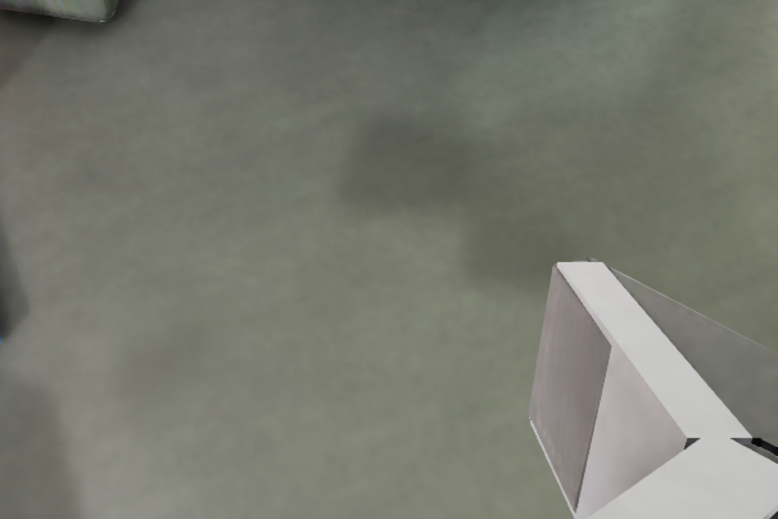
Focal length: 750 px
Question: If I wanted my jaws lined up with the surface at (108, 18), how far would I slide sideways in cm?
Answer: left 6.7

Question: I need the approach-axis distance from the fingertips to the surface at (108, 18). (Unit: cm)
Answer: 24.0

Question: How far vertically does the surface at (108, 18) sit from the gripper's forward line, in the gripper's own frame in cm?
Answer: up 0.6

